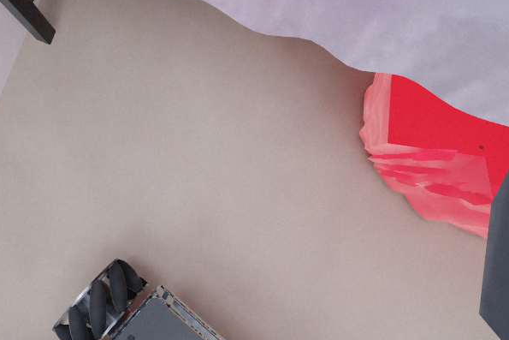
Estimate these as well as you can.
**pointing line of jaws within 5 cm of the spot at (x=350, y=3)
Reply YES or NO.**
NO

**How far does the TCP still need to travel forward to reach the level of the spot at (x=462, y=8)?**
Estimated 19.5 cm.

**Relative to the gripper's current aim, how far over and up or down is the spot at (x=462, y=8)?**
It needs 12.3 cm to the right and 2.6 cm up.

